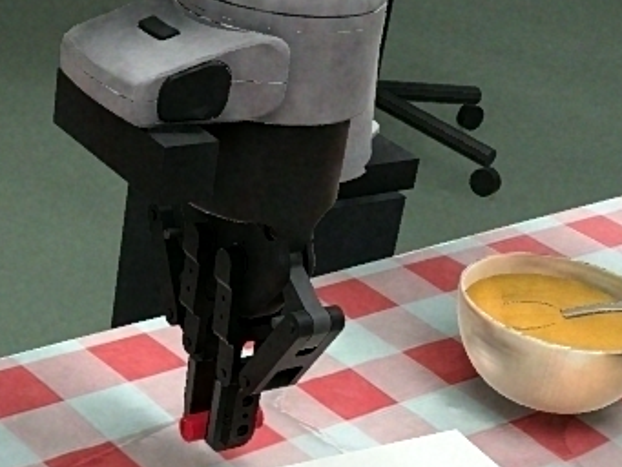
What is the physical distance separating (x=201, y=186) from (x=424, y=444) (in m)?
0.17

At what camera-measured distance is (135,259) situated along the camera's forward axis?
1.15 m

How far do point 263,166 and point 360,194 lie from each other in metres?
0.45

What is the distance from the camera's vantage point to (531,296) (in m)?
0.89

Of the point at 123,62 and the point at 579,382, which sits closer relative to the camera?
the point at 123,62

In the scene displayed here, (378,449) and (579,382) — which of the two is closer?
(378,449)

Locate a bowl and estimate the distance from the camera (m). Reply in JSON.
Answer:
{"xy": [560, 367], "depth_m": 0.819}

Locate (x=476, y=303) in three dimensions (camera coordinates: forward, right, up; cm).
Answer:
(87.1, 9.0, -3.9)

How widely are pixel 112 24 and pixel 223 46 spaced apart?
0.05 metres

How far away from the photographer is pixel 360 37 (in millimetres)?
638

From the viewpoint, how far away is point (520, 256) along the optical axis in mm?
912

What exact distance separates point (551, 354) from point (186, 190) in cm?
27.4

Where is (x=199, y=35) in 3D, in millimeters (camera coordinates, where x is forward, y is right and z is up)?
(623, -44, 78)

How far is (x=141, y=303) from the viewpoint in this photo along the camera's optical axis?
1147 mm

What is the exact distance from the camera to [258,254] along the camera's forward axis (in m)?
0.68

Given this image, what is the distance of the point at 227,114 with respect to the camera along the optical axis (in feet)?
2.06

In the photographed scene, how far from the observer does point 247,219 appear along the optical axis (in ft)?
2.17
